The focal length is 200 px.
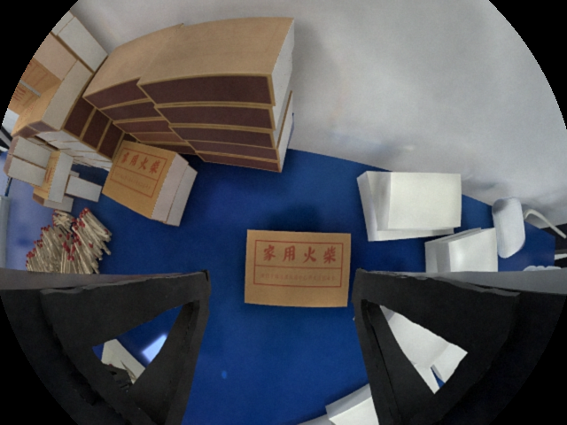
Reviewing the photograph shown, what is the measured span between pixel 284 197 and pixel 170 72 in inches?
3.31

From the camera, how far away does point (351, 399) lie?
8.5 centimetres

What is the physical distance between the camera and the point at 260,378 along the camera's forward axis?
0.096m

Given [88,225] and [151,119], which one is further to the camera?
[88,225]

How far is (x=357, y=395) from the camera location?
0.086 m

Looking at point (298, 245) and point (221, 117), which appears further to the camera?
point (298, 245)

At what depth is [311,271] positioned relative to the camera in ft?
0.300

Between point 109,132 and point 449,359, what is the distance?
26.1 centimetres

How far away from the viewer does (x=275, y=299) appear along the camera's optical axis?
0.090 m

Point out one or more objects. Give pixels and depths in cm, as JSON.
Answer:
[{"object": "white tray", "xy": [432, 189], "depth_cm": 8.3}, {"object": "tan matchbox", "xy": [298, 281], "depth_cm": 9.1}]

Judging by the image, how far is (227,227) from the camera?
11.2 cm

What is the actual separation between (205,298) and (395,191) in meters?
0.093

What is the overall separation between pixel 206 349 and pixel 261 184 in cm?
10.8

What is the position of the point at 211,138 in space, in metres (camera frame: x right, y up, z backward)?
(-0.033, 0.034, -0.085)

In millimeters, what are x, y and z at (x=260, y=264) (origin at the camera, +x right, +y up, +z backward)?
(-11, -24, -93)

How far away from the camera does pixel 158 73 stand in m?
0.048

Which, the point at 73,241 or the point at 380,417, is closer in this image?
the point at 380,417

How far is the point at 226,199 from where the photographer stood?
0.115m
